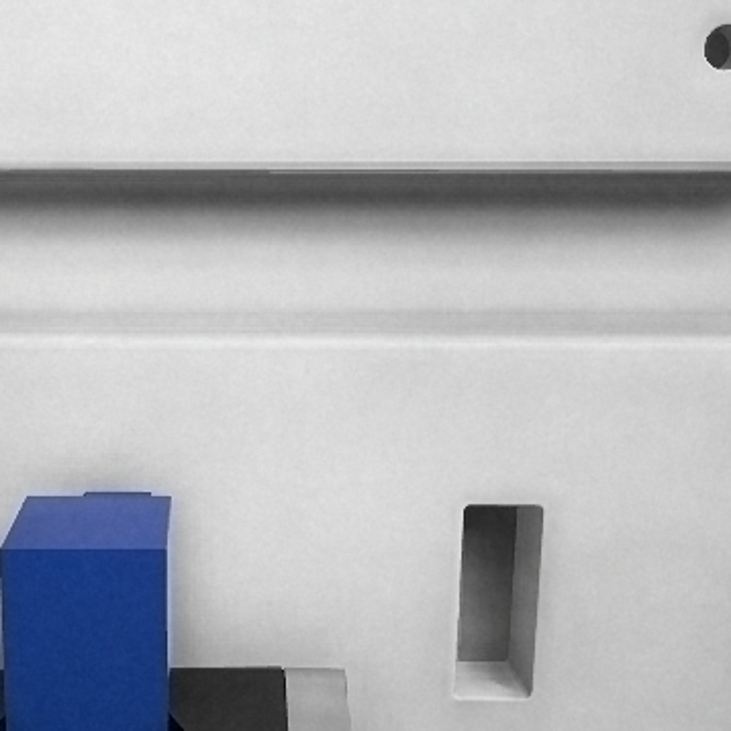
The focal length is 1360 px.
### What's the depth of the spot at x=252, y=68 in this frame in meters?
0.122

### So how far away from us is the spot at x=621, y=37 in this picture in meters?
0.125

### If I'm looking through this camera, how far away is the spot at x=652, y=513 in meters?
0.132

